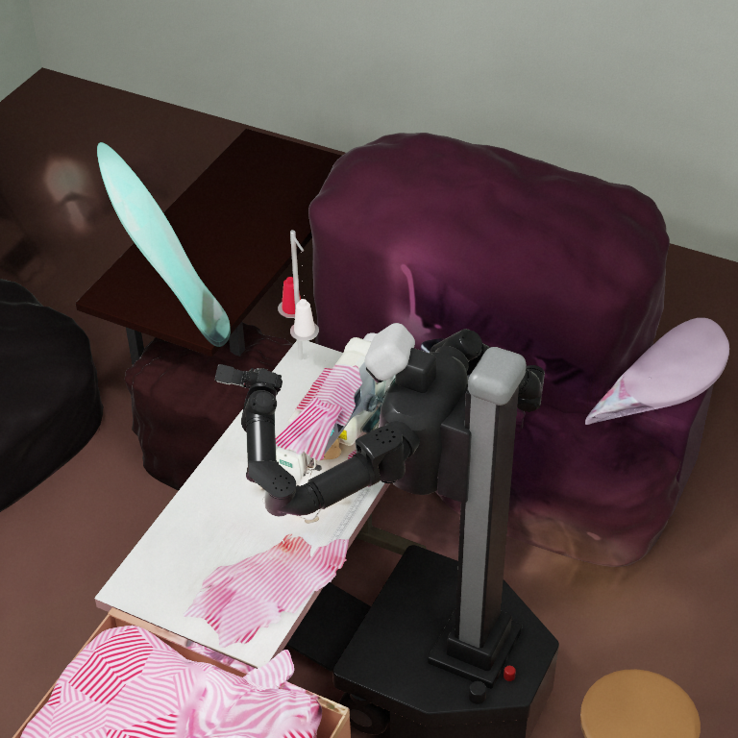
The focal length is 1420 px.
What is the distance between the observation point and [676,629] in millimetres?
4830

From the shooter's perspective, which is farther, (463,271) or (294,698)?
(463,271)

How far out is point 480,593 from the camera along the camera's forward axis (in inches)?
162.59

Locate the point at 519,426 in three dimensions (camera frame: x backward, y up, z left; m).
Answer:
(-4.954, -0.200, -0.526)

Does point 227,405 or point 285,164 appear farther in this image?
point 285,164

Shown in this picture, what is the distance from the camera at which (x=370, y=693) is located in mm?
4348

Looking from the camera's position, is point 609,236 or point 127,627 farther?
point 609,236

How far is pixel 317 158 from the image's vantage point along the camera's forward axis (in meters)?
5.599

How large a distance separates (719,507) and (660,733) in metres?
1.393

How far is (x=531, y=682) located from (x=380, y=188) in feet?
5.829

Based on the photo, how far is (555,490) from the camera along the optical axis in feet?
15.983

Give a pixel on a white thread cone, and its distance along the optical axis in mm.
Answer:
[303, 327], 4537 mm

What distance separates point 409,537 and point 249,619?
126.8 cm

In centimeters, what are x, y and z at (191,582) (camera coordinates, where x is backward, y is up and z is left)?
(-407.5, -61.5, 51.0)

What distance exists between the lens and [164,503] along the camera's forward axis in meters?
5.273

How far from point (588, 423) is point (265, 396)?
154.3cm

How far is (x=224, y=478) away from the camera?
4.366 m

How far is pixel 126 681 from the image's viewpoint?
12.389 feet
